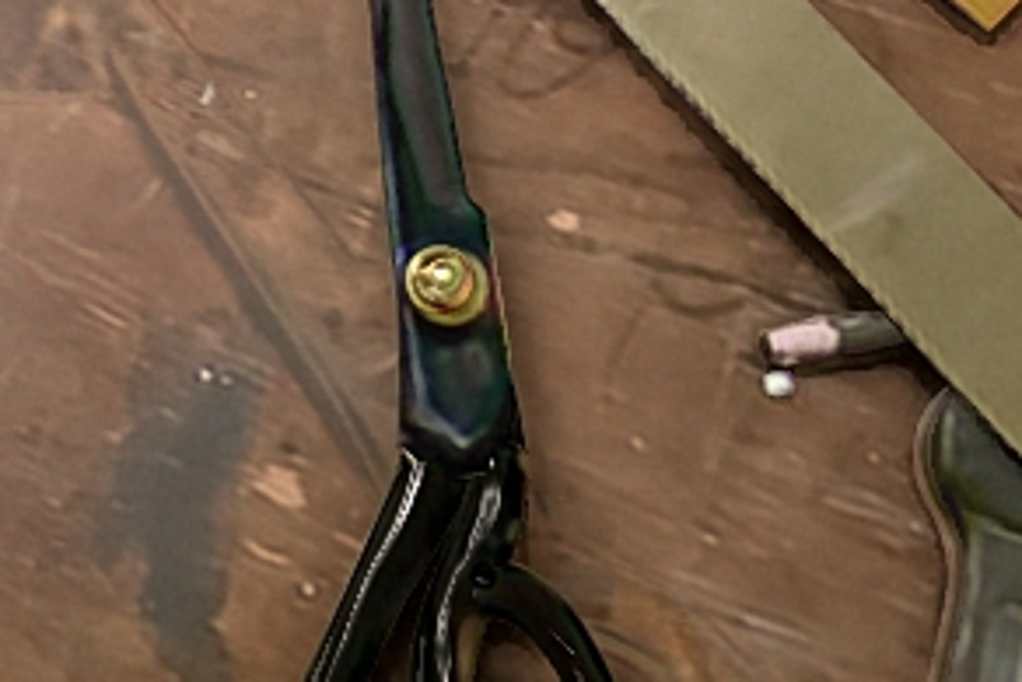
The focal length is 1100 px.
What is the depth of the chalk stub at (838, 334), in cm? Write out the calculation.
Actual span ~ 2.8 cm
Edges: (759, 348), (893, 325)
Apparent span = sqrt((893 - 759)**2 + (348 - 325)**2) = 136 px
Distance = focal length * actual span / apparent span = 1100 * 2.8 / 136 = 22.6 cm
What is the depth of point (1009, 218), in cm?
23.4
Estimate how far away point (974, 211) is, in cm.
23.4
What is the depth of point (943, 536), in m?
0.222
